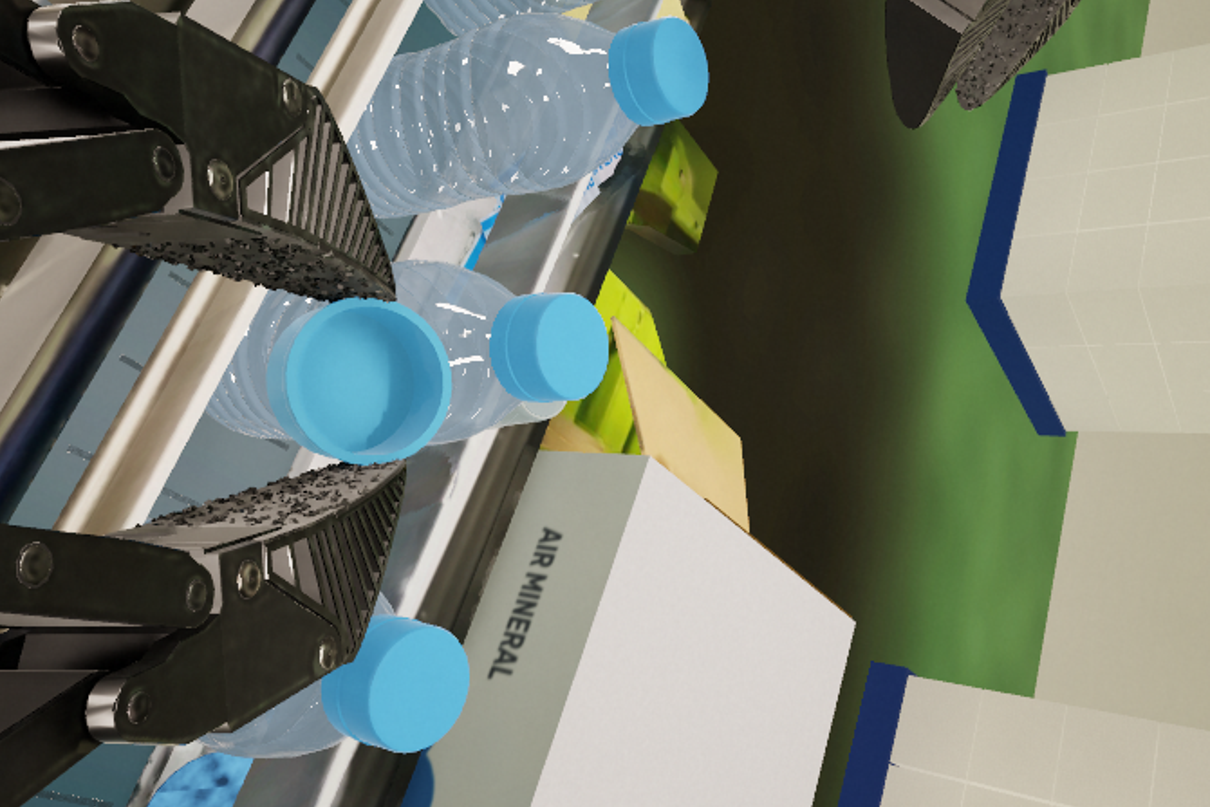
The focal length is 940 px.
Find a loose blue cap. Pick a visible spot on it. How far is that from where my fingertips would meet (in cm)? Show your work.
Where the fingertips would meet: at (373, 381), depth ≈ 19.8 cm
Loose blue cap: at (356, 367), depth ≈ 19.8 cm
Ahead = object depth - fingertip depth = 19.8 - 19.8 = 0.0 cm
Right of the fingertips ≈ -0.4 cm
Down from the fingertips ≈ -0.3 cm
Distance = √(ahead² + right² + down²) = √(0.0² + (-0.4)² + (-0.3)²) = 0.5 cm
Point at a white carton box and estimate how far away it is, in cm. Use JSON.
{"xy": [609, 806], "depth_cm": 53.8}
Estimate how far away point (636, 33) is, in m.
0.313
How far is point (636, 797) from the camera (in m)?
0.557
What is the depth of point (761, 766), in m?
0.671
